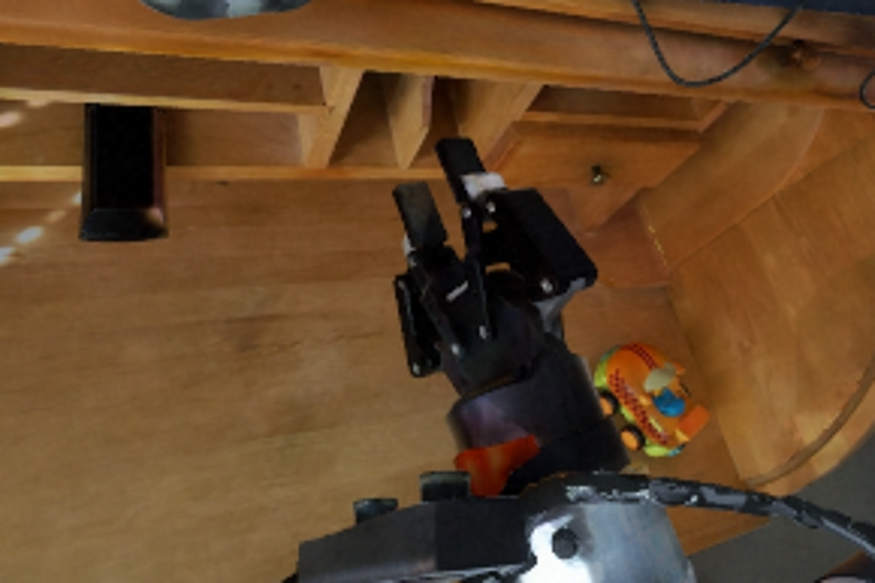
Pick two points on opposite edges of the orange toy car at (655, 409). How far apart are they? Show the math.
True span ≈ 12.3 cm
Endpoints: (615, 346), (681, 449)
Span in pixels = √((681 − 615)² + (449 − 346)²) = 122 px
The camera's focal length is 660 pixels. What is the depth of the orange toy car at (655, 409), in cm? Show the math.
Depth = focal length × true span ÷ span in pixels = 660 × 12.3 ÷ 122 = 66.5 cm
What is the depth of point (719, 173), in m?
0.761
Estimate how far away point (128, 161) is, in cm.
45.0
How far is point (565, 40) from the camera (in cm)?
40.3
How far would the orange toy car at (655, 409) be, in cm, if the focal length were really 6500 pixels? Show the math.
Depth = focal length × true span ÷ span in pixels = 6500 × 12.3 ÷ 122 = 655.3 cm
